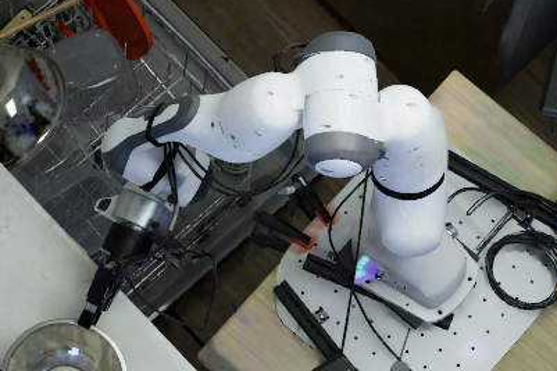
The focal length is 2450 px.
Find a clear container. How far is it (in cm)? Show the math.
Position in the image: (95, 71)
Endpoints: (65, 82), (131, 65)
Apparent span = sqrt((131 - 65)**2 + (82 - 65)**2) = 68 px
Physical span ~ 12.9 cm
Depth = focal length * physical span / apparent span = 2450 * 12.9 / 68 = 464.8 cm
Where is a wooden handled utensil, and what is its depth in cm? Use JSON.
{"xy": [56, 10], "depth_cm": 454.5}
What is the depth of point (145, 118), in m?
3.770
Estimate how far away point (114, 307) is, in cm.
400.3
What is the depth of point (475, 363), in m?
4.168
